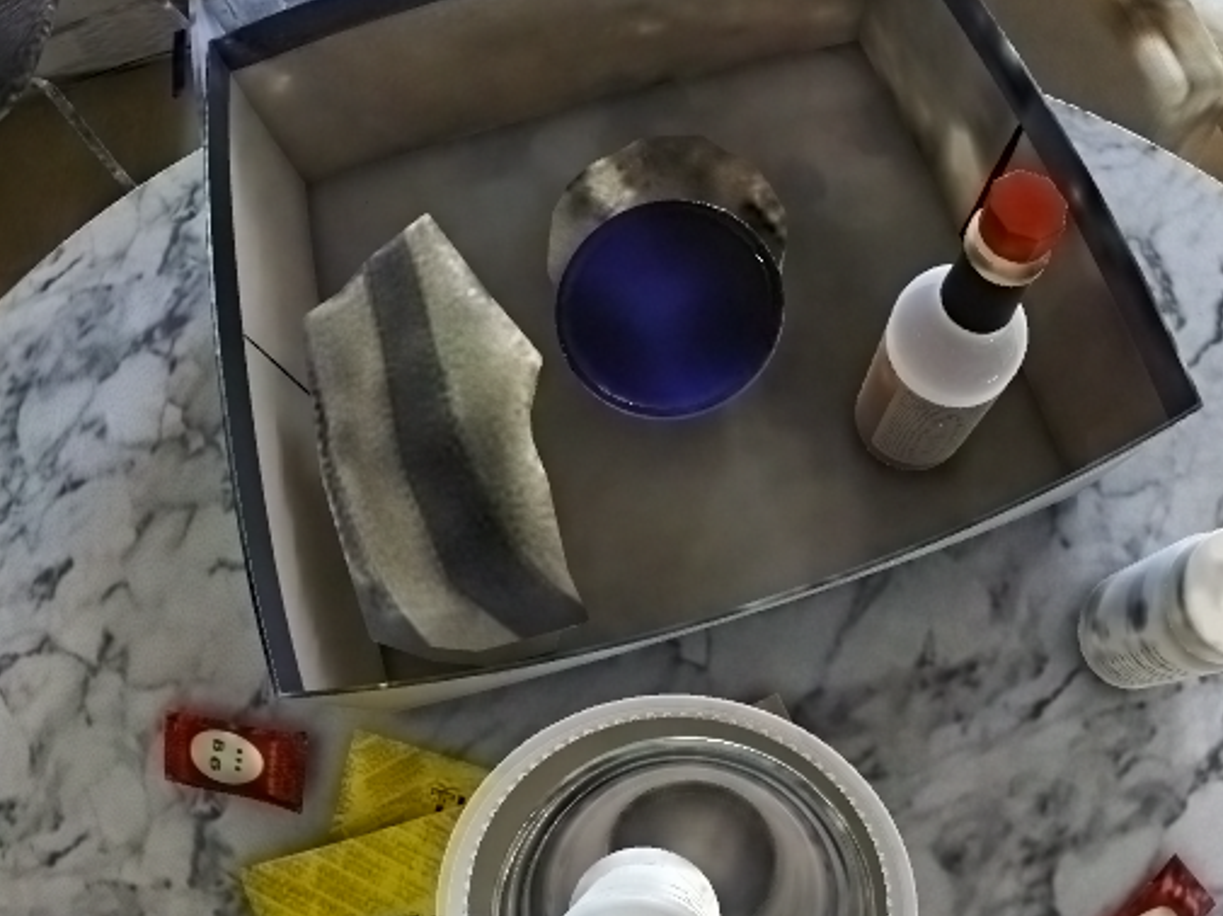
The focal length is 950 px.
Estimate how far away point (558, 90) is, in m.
0.460
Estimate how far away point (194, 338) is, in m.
0.425
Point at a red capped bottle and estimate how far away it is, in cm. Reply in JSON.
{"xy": [977, 323], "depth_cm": 28.7}
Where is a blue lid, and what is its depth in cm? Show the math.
Location: (647, 279)
Edge pixels: (589, 389), (751, 228)
Span in pixels = sqrt((751 - 589)^2 + (389 - 228)^2) = 228 px
Actual span: about 8.6 cm
Depth = focal length * actual span / span in pixels = 950 * 8.6 / 228 = 35.8 cm
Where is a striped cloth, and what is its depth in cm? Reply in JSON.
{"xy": [449, 551], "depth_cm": 28.7}
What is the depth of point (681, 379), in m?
0.346
